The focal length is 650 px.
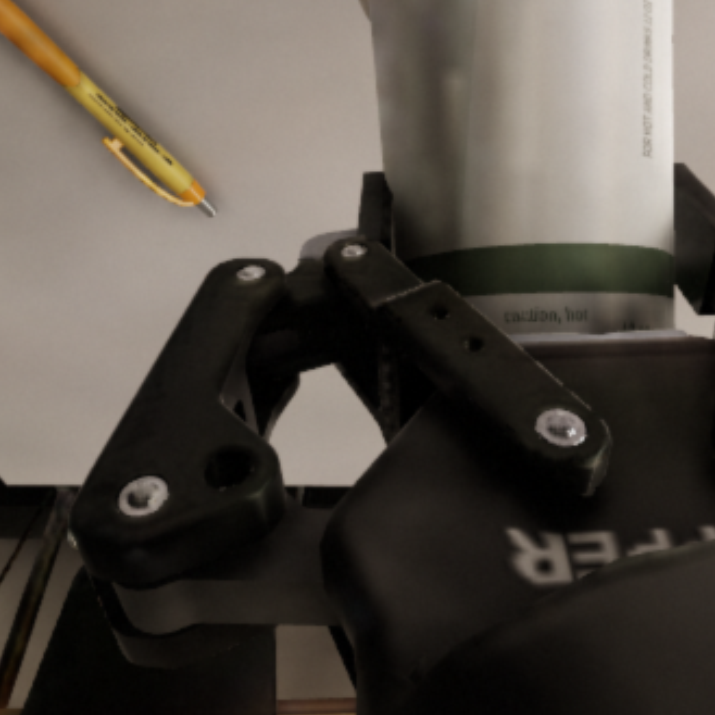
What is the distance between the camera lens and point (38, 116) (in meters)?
0.27

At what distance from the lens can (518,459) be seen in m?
0.08

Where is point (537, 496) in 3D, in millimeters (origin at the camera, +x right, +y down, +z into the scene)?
(22, 16, 78)

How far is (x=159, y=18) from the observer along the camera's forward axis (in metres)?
0.23

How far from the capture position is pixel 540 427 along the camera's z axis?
78mm

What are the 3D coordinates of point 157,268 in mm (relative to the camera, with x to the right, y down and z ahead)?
(-102, -49, 344)

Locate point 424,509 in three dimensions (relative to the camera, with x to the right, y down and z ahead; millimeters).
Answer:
(8, 17, 79)

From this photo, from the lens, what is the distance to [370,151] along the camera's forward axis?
0.27m

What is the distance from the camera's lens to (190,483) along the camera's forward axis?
0.269ft

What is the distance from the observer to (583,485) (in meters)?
0.07

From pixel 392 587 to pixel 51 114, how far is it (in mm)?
264

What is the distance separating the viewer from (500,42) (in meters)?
0.12

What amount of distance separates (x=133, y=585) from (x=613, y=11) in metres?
0.12

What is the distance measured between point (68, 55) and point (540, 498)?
24.9 cm

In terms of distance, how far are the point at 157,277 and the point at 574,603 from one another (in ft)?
1.08

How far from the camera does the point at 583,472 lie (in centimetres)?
7.4

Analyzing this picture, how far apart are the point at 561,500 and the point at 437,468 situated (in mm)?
15

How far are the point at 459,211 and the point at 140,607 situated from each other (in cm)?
8.4
